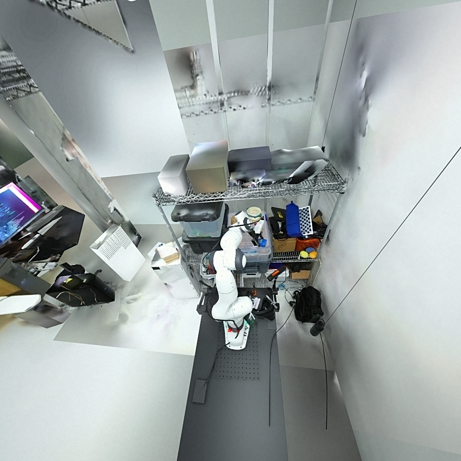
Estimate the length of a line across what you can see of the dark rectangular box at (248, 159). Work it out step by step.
Physical span ≈ 32.4 cm
Opposite edges: (227, 163), (271, 156)
Apparent span = √((271 - 227)² + (163 - 156)²) = 45 px
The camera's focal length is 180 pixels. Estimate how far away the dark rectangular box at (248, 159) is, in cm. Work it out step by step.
Depth = focal length · physical span / apparent span = 180 · 32.4 / 45 = 129.6 cm
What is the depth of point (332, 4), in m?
1.363
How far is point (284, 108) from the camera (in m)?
1.864
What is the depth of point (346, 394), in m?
1.540
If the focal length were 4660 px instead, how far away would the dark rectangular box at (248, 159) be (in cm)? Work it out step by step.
Depth = focal length · physical span / apparent span = 4660 · 32.4 / 45 = 3355.2 cm
